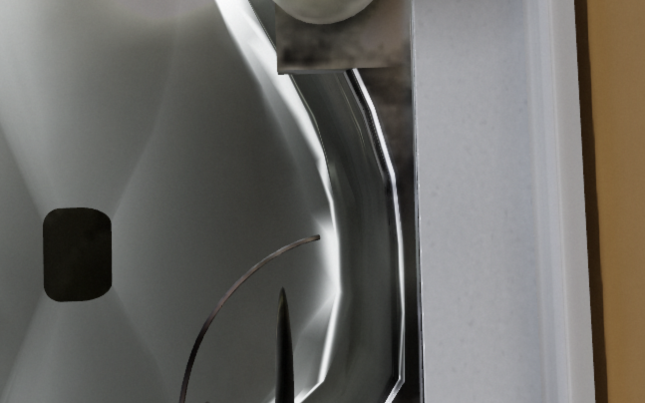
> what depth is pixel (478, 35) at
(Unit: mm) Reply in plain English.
Pixel (478, 35) lies at roughly 547 mm from the camera.
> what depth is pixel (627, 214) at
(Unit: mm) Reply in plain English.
Pixel (627, 214) lies at roughly 457 mm from the camera.
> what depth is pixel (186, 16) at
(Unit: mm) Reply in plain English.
Pixel (186, 16) lies at roughly 760 mm from the camera.
